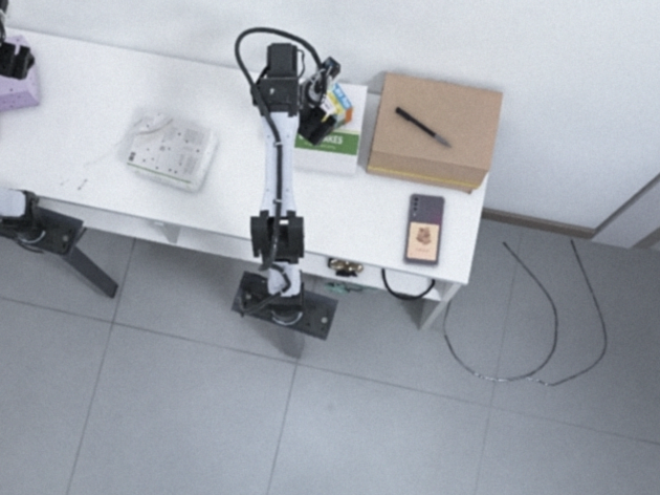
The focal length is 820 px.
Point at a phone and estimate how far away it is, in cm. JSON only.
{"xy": [418, 246], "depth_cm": 183.8}
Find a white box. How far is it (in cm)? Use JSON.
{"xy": [153, 146], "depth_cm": 186.7}
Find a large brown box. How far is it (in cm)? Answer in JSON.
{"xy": [479, 123], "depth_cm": 174.5}
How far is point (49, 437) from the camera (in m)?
2.530
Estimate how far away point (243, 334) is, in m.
2.550
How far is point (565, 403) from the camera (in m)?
2.440
